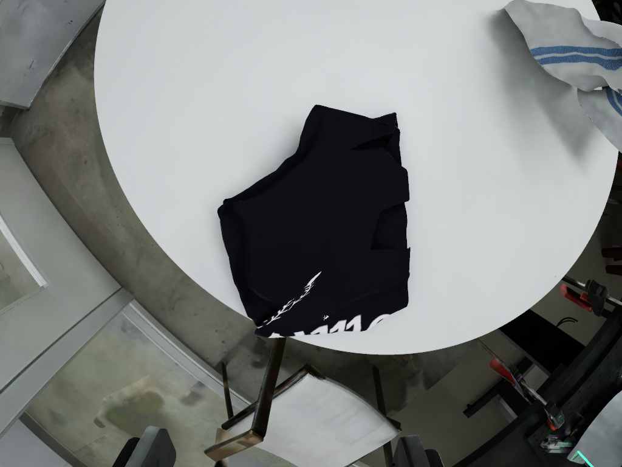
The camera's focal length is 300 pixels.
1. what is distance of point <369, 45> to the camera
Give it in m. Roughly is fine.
About 0.31 meters.
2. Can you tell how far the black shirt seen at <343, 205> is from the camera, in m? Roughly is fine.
0.28 meters.
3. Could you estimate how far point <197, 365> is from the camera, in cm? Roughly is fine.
Close to 113 centimeters.
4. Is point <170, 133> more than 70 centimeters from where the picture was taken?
Nope.
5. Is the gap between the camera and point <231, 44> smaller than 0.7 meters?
Yep.
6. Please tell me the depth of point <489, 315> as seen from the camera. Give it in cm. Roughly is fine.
40 centimeters or so.
